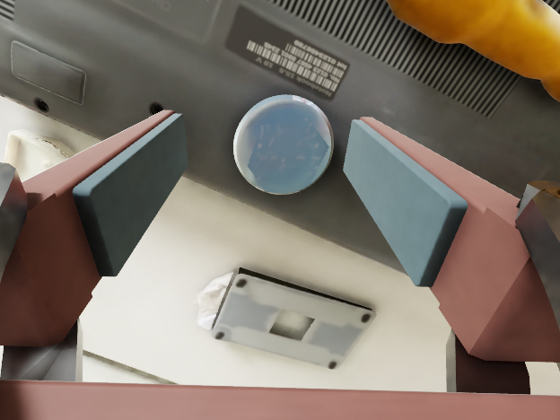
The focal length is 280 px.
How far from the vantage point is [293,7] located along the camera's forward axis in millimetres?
104

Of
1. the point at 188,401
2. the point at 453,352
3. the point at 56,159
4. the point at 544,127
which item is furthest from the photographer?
the point at 56,159

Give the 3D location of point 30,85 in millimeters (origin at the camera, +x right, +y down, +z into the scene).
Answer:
(-111, -55, 114)

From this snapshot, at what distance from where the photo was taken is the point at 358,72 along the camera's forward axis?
4.52 inches

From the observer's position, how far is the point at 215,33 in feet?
0.347

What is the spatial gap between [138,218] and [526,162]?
162 mm

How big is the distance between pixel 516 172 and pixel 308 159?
9.7cm

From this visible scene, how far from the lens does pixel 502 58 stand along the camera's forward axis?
0.100m

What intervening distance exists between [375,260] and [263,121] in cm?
10.2

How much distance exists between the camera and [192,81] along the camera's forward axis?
113mm

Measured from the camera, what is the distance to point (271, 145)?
0.388 ft

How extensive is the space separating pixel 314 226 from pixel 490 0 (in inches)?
4.20

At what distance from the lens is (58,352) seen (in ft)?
0.140

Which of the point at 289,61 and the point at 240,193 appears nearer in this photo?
the point at 289,61

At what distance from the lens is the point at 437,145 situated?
0.129 metres

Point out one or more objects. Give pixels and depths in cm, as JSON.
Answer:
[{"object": "crumpled white scrap", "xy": [204, 319], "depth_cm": 20.6}, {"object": "grey bracket plate", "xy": [258, 293], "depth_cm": 19.2}, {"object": "yellow screwdriver", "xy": [503, 30], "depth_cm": 9.1}, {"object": "blue disc", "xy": [293, 136], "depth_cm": 11.7}]

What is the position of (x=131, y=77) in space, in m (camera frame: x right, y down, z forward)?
(-0.064, -0.057, 0.112)

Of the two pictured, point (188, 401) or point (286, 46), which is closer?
point (188, 401)
